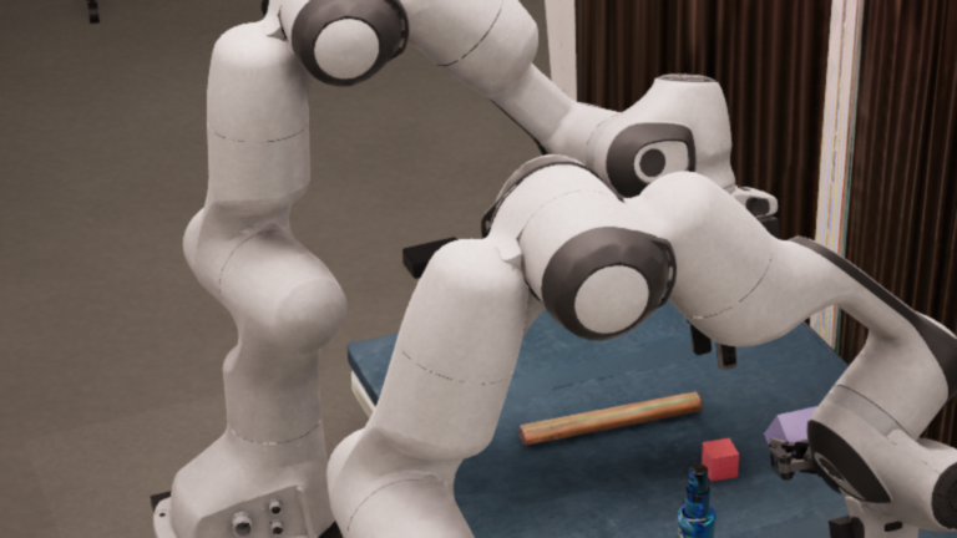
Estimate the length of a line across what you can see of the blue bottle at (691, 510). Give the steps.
True span ≈ 4.1 cm
Endpoints: (677, 510), (716, 512)
Span in the image = sqrt((716 - 677)^2 + (512 - 510)^2) = 39 px
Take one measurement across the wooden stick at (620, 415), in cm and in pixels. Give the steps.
True span ≈ 24.2 cm
Endpoints: (519, 435), (701, 400)
Span in the image = sqrt((701 - 519)^2 + (435 - 400)^2) = 185 px
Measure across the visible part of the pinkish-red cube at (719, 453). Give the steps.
True span ≈ 4.9 cm
Endpoints: (717, 439), (723, 479)
Span in the image = sqrt((723 - 717)^2 + (479 - 439)^2) = 40 px
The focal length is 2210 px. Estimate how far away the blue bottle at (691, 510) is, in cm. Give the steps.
Distance from the camera = focal length * true span / span in the image = 2210 * 4.1 / 39 = 232.3 cm
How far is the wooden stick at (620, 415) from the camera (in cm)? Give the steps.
Distance from the camera = focal length * true span / span in the image = 2210 * 24.2 / 185 = 289.1 cm
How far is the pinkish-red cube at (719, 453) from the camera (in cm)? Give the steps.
Distance from the camera = focal length * true span / span in the image = 2210 * 4.9 / 40 = 270.7 cm
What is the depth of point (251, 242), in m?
2.456
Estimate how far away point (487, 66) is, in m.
2.367
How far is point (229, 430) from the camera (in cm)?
258.0
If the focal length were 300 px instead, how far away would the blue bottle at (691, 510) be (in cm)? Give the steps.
Distance from the camera = focal length * true span / span in the image = 300 * 4.1 / 39 = 31.5 cm
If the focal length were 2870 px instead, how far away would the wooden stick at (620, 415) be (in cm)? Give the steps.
Distance from the camera = focal length * true span / span in the image = 2870 * 24.2 / 185 = 375.4 cm
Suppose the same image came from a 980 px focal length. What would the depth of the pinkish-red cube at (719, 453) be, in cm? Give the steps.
Distance from the camera = focal length * true span / span in the image = 980 * 4.9 / 40 = 120.0 cm
